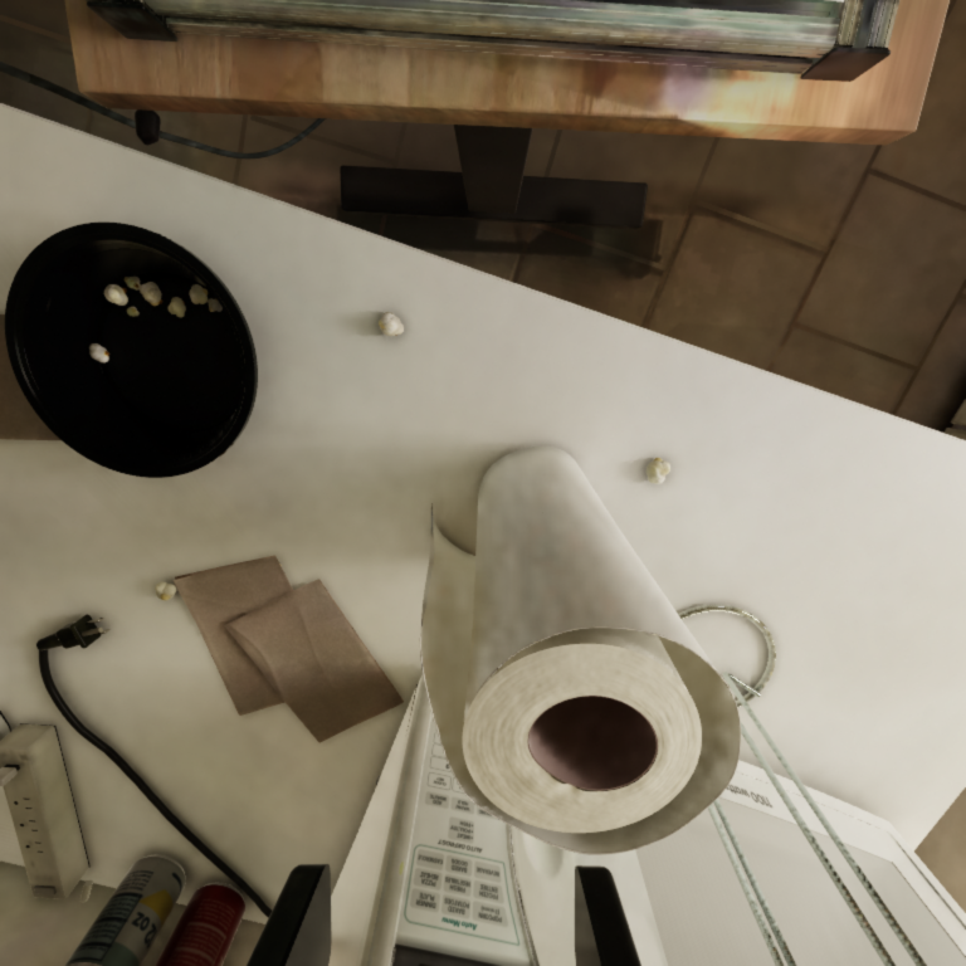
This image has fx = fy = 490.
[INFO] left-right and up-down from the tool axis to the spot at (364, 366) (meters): 0.09 to the left and 0.18 up
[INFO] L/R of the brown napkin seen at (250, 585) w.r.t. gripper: left
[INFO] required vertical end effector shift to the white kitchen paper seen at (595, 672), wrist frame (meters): 0.02 up
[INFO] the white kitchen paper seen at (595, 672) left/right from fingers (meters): 0.04 to the right
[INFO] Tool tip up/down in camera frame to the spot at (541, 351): up
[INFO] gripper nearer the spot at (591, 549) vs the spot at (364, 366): spot at (591, 549)
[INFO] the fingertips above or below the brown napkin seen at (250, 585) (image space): below
